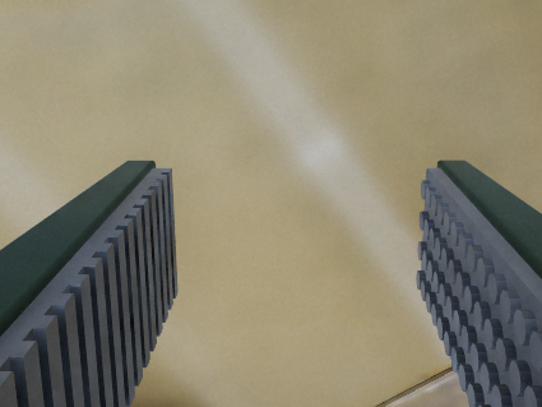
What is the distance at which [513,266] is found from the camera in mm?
62

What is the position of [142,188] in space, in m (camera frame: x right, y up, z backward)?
(-0.018, 0.002, -0.091)

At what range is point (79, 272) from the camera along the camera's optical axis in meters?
0.06

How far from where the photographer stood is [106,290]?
0.07 m

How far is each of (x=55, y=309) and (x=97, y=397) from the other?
1.4cm

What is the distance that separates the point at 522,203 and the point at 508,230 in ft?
0.04

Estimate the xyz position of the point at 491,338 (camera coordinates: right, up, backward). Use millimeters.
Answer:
(23, -14, -65)

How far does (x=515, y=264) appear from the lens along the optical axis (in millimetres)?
62

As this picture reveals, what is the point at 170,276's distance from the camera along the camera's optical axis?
102 millimetres

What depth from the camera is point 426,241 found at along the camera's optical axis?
0.10 m

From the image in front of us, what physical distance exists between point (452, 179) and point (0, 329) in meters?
0.07

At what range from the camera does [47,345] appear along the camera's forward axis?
52 mm

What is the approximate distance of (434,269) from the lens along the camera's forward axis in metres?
0.09

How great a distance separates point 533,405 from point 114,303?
0.04m

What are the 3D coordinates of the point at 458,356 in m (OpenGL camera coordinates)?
(0.024, -0.019, -0.079)

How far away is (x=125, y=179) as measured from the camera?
0.09 meters
